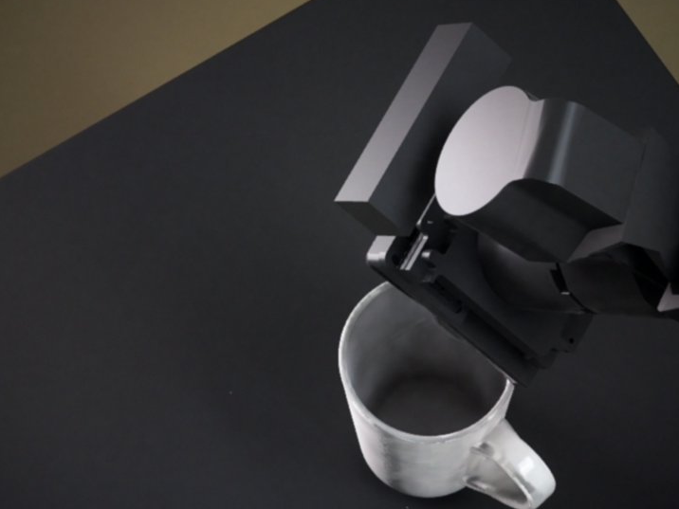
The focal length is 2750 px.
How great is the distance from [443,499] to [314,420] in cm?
7.8

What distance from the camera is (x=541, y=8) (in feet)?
4.868

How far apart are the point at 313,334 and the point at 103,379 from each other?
111 millimetres

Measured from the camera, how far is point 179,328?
142.4cm

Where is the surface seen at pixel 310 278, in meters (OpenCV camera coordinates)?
(-0.015, 0.012, 1.432)

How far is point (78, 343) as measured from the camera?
142.3cm

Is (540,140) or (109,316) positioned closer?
(540,140)

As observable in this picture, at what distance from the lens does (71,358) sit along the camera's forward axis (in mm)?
1420

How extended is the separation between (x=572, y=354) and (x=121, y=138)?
0.873 feet

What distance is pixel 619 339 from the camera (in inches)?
55.76

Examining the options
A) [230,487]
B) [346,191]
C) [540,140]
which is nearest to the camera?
[540,140]

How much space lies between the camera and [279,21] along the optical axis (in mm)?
1485

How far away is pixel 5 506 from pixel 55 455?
0.036 metres

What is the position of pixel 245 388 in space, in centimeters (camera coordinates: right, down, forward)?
(-4.9, 6.9, 141.2)

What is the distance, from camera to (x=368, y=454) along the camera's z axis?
1.359 m

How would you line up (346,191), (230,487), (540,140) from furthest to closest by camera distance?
(230,487) → (346,191) → (540,140)

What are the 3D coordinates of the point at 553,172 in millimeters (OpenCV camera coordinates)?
(81, -31, 1042)

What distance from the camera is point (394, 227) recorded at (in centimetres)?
111.6

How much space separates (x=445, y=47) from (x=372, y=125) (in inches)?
12.91

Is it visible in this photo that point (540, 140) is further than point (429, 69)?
No

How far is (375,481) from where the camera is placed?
1.393m

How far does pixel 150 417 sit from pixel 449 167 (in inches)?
14.48

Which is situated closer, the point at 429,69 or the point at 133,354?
the point at 429,69
